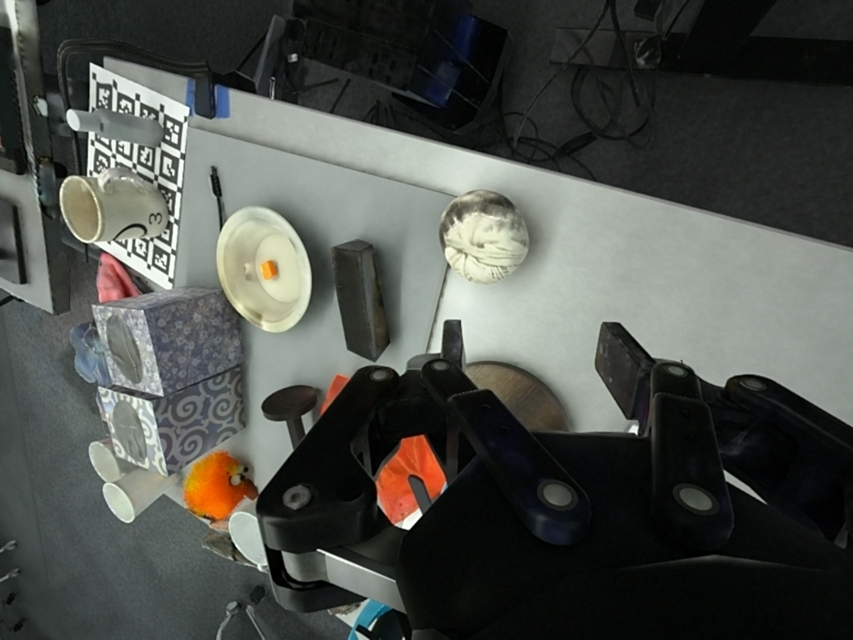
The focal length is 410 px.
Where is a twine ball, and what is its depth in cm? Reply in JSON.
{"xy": [472, 225], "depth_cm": 36.2}
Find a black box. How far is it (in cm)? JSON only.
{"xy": [366, 318], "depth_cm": 44.7}
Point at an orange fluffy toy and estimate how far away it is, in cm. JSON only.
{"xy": [212, 492], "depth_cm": 60.8}
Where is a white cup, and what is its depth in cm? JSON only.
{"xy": [123, 489], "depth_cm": 68.0}
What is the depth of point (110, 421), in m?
0.564
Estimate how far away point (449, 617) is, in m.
0.062
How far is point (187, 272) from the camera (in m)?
0.621
